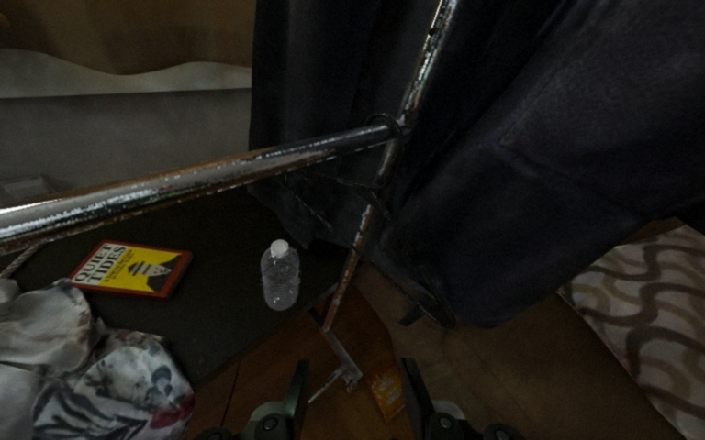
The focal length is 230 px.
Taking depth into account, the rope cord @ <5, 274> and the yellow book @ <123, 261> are 17.8 centimetres apart.
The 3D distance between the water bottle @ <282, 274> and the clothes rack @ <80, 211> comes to 28.9 centimetres.
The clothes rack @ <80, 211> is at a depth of 10.9 centimetres.
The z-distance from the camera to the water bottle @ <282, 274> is 38.2 centimetres.
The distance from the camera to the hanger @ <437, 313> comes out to 34.4 centimetres.
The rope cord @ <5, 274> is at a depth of 42.8 centimetres.
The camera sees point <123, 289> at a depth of 44.2 centimetres.
